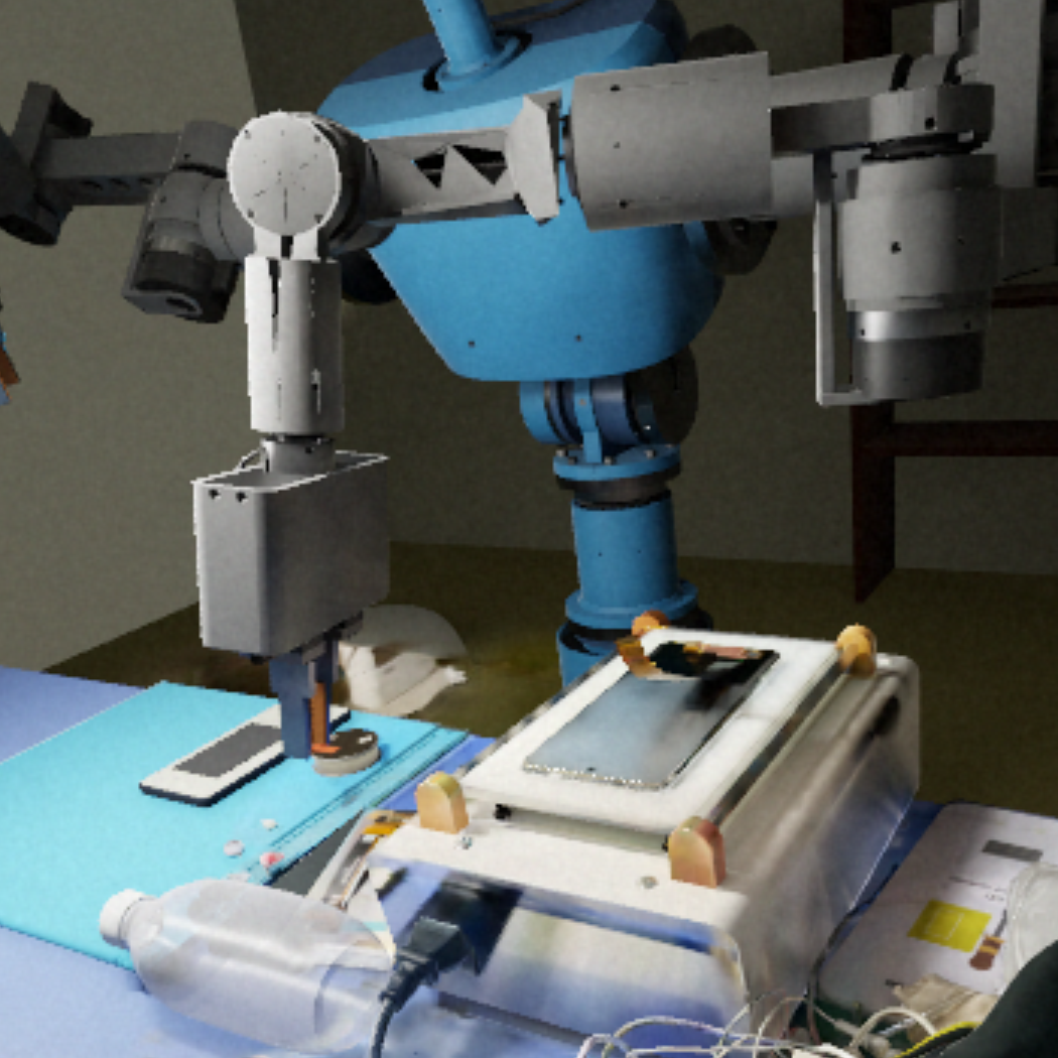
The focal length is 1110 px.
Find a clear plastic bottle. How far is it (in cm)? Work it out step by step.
Location: (255, 993)
Edge pixels: (229, 1030), (276, 889)
Apparent size = √((276 - 229)² + (1030 - 889)²) = 149 px
Physical size ≈ 6.7 cm
Depth = focal length × physical size / apparent size = 1110 × 6.7 / 149 = 49.9 cm
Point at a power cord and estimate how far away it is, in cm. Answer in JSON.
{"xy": [442, 941], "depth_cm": 49.2}
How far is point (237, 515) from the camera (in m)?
0.531
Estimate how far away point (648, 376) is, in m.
0.976
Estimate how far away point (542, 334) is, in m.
0.911
